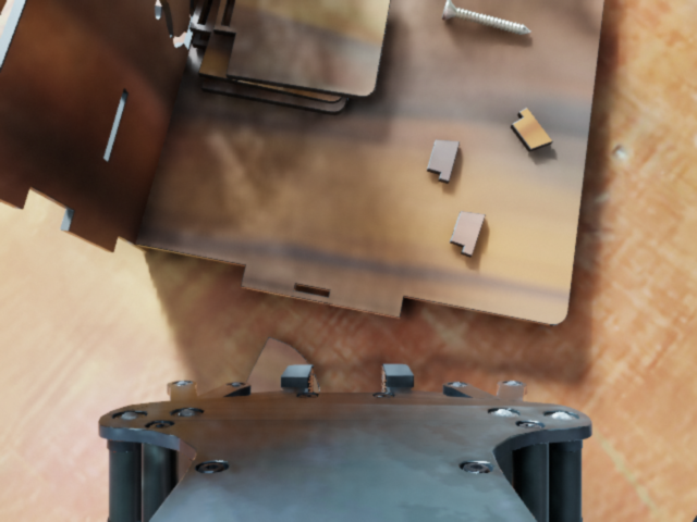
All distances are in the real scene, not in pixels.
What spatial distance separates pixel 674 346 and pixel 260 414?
0.620 feet

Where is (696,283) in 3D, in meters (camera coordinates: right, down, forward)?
(0.141, 0.009, 0.231)

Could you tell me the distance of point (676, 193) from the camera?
9.38 inches

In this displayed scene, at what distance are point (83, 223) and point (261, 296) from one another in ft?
0.246

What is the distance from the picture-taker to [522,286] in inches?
8.55

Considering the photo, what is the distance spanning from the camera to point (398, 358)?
0.226m

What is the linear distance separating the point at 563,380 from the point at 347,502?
178 mm

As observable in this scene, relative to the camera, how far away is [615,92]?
24.7 cm

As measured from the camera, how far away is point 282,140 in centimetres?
22.9

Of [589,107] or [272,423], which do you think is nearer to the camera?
[272,423]

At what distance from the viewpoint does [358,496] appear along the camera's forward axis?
0.070m

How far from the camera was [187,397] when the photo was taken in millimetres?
133

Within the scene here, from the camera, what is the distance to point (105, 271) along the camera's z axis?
9.15 inches

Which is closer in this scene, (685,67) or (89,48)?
(89,48)

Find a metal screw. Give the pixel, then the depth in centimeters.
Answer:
(493,23), 23.6 centimeters

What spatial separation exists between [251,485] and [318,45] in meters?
0.192

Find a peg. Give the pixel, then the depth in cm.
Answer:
(466, 223), 21.9 cm

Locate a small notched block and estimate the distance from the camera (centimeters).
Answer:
(447,150), 22.5 centimeters

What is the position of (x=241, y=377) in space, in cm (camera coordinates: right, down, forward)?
(-4.2, 4.6, 22.4)

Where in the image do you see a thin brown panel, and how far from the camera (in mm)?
(210,63), 228 mm

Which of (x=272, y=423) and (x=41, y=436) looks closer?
(x=272, y=423)
